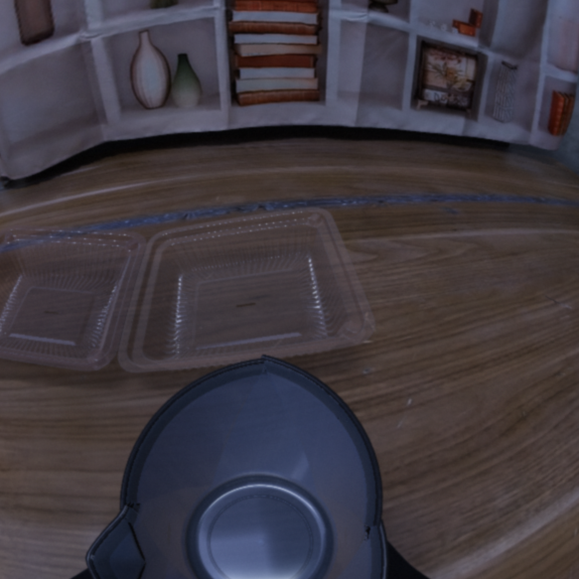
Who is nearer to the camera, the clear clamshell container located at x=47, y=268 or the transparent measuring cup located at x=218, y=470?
The transparent measuring cup

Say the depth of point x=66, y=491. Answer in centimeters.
13.6 cm

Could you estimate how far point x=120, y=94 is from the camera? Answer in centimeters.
39.9 cm

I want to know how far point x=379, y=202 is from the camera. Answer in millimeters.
375 mm

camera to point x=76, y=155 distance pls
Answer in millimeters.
490 mm

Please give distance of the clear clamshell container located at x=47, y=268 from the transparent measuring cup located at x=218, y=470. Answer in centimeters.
24.1 cm

